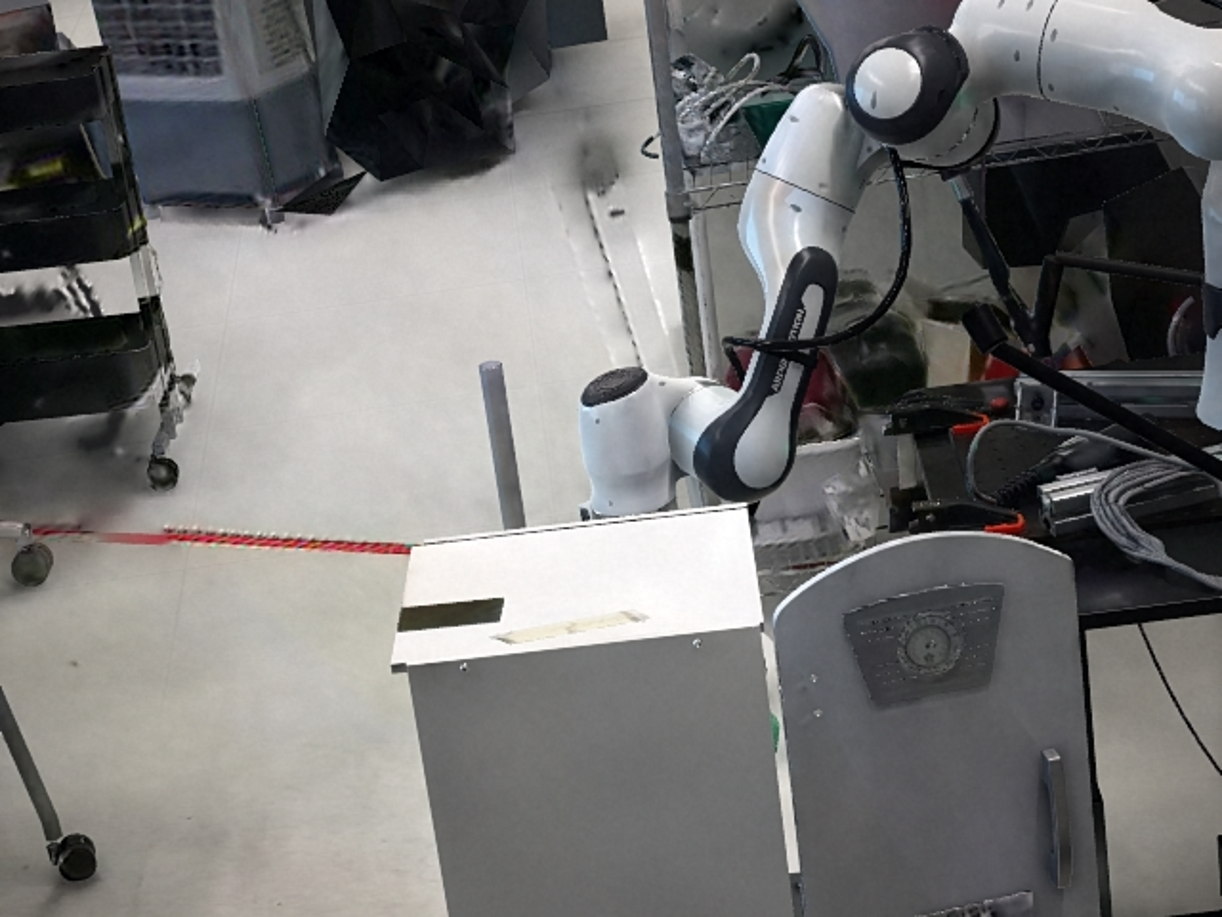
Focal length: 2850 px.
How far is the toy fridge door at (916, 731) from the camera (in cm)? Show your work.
Actual size ≈ 25.6 cm
Opposite edges: (787, 741), (1085, 719)
Size in the image = √((1085 − 787)² + (741 − 719)²) = 299 px
Distance = focal length × actual size / size in the image = 2850 × 25.6 / 299 = 244.0 cm
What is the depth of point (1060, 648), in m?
2.36
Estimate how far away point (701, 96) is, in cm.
388.8
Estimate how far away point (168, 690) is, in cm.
424.6
